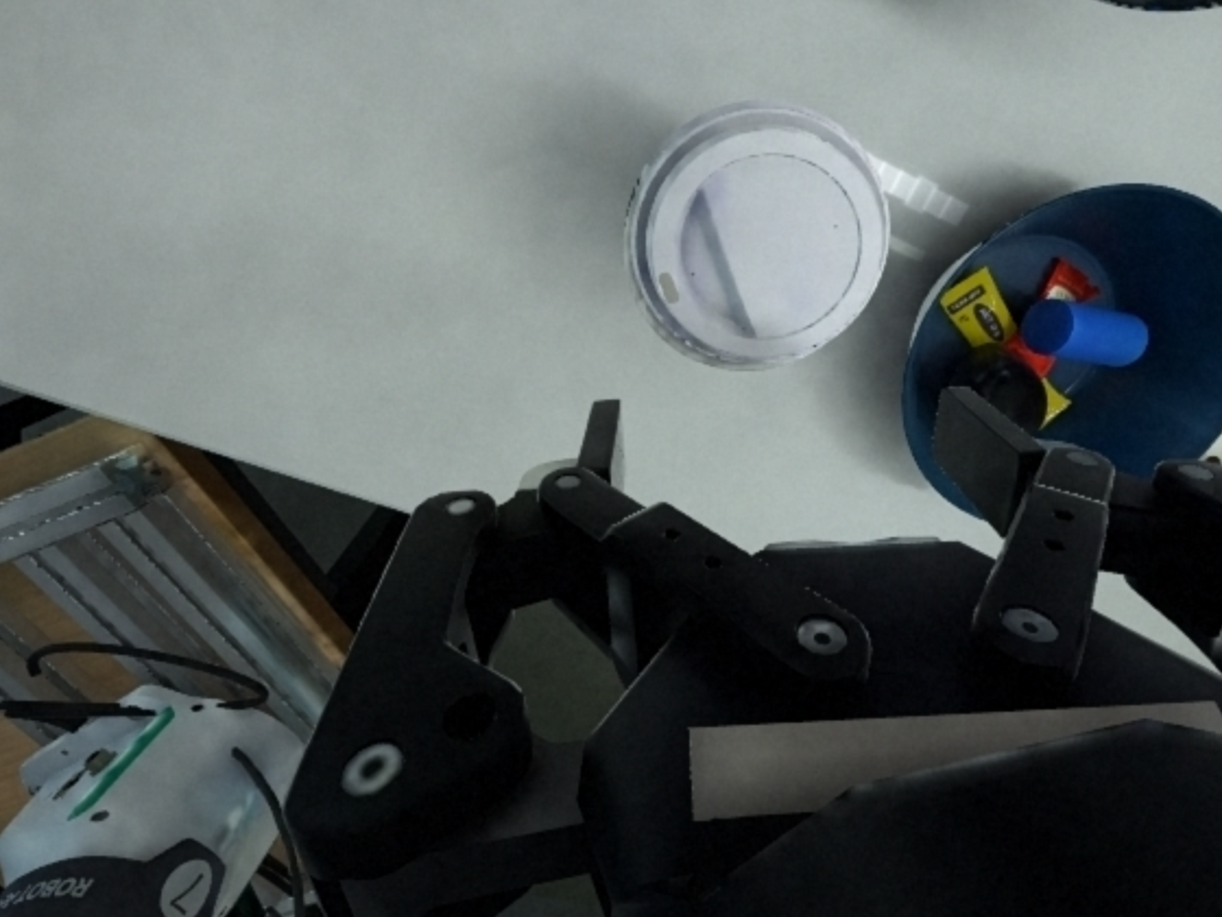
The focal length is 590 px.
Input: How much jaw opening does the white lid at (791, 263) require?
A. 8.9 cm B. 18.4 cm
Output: A. 8.9 cm
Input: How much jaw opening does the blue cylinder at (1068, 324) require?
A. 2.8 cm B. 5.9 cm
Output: A. 2.8 cm
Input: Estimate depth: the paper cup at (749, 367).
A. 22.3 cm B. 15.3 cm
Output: A. 22.3 cm
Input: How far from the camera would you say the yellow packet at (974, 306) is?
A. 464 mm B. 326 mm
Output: B. 326 mm
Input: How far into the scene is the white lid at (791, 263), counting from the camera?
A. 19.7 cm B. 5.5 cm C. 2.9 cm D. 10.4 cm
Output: A. 19.7 cm
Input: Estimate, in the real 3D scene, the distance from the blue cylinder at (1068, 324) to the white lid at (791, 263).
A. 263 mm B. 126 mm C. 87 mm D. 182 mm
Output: D. 182 mm
